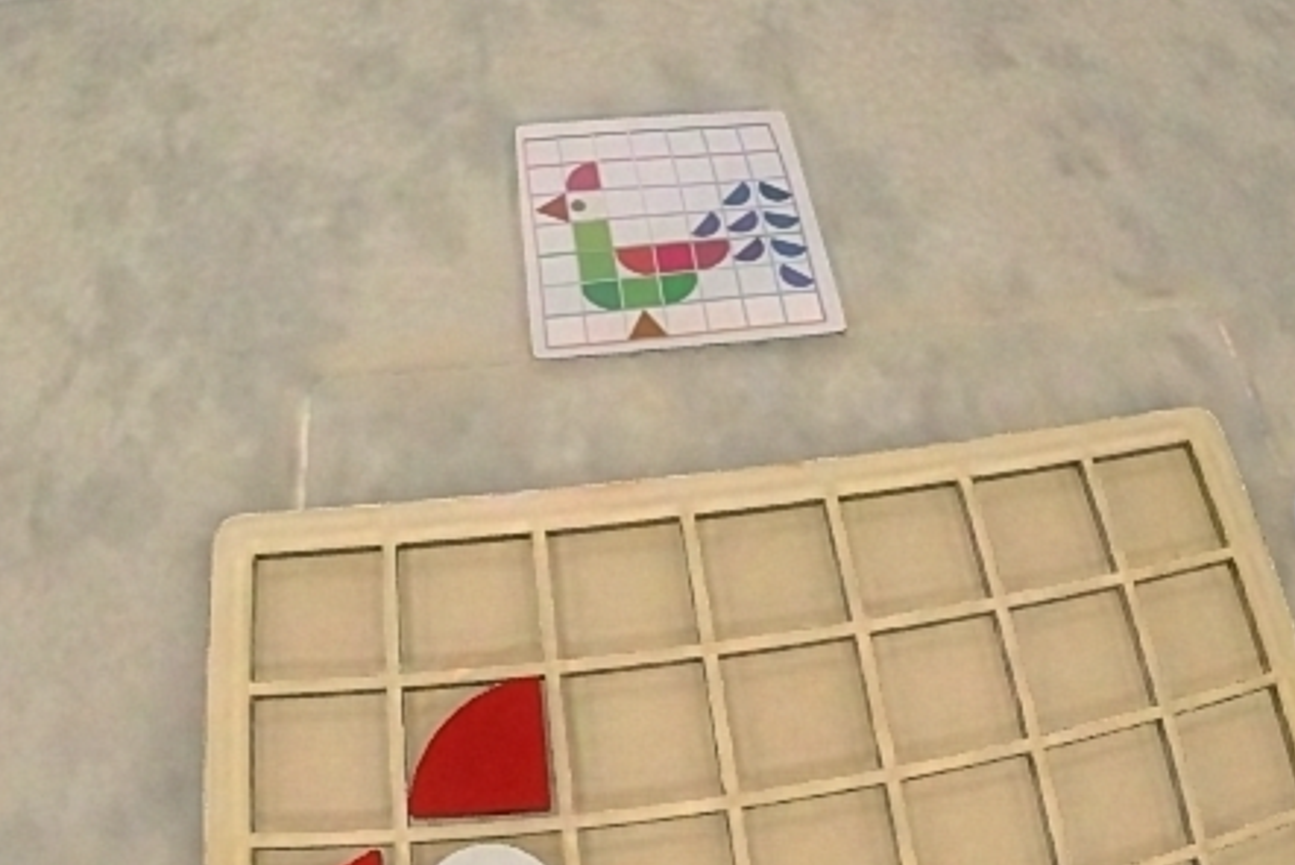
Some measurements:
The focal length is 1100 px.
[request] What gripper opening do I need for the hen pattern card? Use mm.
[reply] 70 millimeters
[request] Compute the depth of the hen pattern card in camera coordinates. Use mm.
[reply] 253 millimeters
